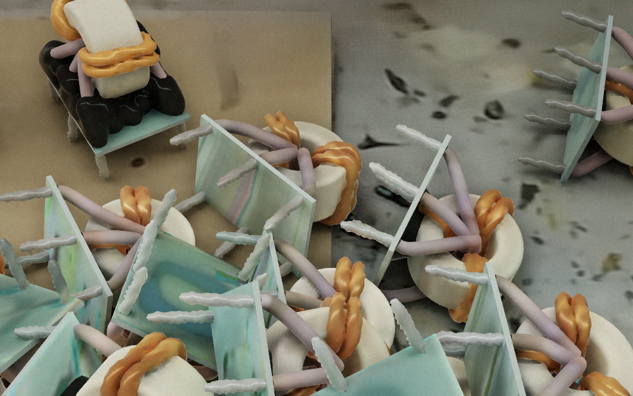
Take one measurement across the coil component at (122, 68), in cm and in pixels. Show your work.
True size ~ 2.7 cm
Edges: (61, 100), (160, 50)
Size in pixels = sqrt((160 - 61)**2 + (100 - 50)**2) = 111 px
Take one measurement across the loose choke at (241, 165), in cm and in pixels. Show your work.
True size ~ 4.7 cm
Edges: (170, 139), (354, 207)
Size in pixels = sqrt((354 - 170)**2 + (207 - 139)**2) = 196 px
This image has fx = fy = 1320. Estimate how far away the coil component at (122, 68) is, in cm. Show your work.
Distance from the camera = focal length * true size / size in pixels = 1320 * 2.7 / 111 = 32.1 cm
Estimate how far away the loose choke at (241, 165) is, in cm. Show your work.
Distance from the camera = focal length * true size / size in pixels = 1320 * 4.7 / 196 = 31.7 cm
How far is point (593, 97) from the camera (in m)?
0.322
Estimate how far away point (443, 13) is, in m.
0.370
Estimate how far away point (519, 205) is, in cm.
32.7
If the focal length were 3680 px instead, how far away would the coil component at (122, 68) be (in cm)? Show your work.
Distance from the camera = focal length * true size / size in pixels = 3680 * 2.7 / 111 = 89.5 cm
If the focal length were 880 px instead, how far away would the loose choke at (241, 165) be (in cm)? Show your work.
Distance from the camera = focal length * true size / size in pixels = 880 * 4.7 / 196 = 21.1 cm
